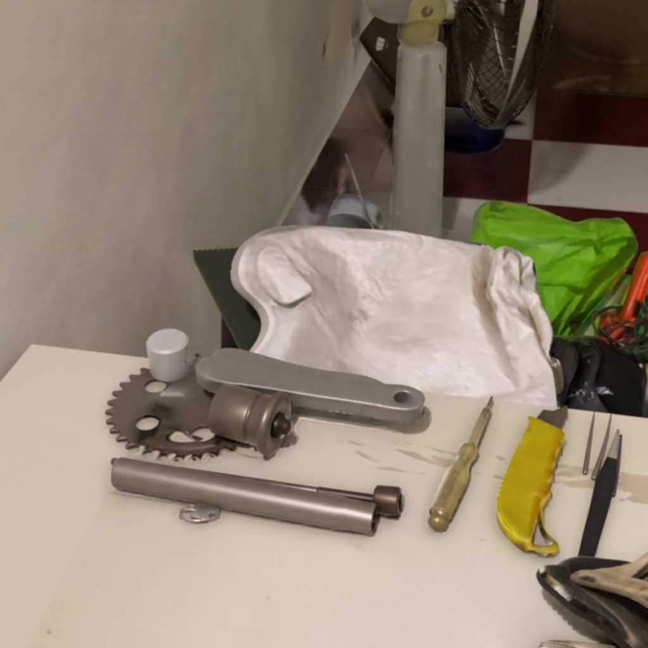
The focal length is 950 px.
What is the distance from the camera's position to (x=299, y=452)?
0.70 m

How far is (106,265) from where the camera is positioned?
101.0 centimetres

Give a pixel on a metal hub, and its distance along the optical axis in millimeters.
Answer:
(236, 415), 685 millimeters

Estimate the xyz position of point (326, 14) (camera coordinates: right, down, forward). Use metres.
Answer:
(0.006, -0.630, 1.944)

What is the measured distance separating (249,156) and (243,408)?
874 millimetres

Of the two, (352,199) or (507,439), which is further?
(352,199)

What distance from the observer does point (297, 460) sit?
69.8cm

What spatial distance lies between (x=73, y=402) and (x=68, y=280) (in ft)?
0.66

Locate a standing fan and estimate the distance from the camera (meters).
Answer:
(420, 191), 1.495 meters

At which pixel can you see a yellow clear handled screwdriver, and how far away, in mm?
[449,493], 645 mm

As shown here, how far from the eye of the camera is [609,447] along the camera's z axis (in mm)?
704

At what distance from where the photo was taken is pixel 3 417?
29.31 inches

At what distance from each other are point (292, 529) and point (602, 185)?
1.42 m

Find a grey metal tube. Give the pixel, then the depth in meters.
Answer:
(213,487), 0.647 meters

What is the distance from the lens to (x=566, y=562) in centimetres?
56.4

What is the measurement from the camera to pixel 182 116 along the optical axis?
1.19 meters

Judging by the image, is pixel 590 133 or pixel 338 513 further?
pixel 590 133

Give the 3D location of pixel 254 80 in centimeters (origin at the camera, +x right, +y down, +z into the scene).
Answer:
(-10.8, -37.9, 148.2)

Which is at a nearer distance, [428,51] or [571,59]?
[428,51]

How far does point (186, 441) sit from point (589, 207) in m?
1.27

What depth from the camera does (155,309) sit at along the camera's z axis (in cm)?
116.4
